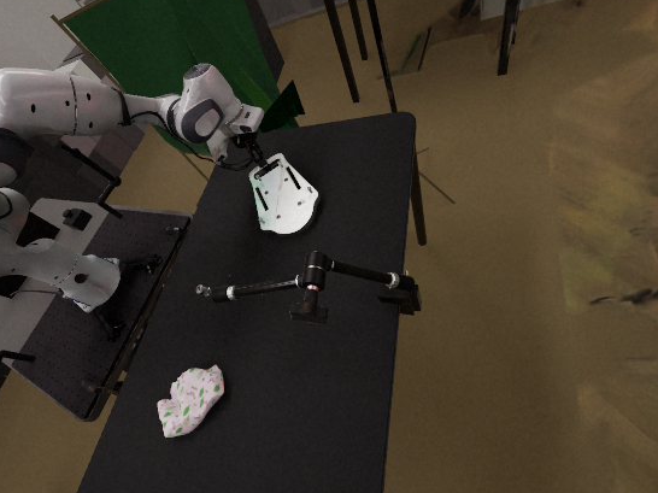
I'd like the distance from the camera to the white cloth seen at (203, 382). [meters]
0.724
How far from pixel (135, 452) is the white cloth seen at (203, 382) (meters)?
0.240
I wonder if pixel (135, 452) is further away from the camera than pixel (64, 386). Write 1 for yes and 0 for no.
0
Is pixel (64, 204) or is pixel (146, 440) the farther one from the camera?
pixel (64, 204)
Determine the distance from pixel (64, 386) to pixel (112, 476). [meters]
0.338
